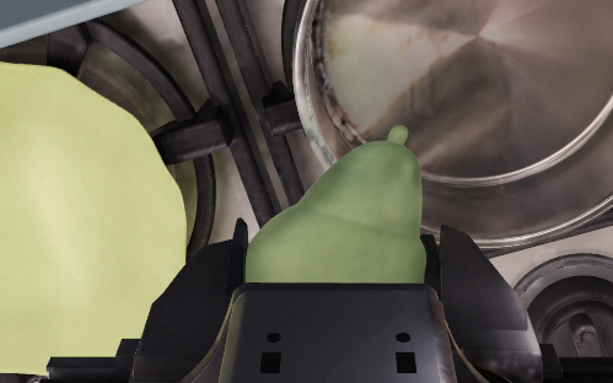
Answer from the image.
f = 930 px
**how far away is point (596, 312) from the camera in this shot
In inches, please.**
11.4

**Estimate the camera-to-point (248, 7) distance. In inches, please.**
10.5

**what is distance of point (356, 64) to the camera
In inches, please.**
9.9

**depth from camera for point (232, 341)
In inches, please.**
4.5

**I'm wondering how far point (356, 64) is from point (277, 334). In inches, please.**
5.8

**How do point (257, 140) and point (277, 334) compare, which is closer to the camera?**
point (277, 334)

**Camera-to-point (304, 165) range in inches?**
11.3

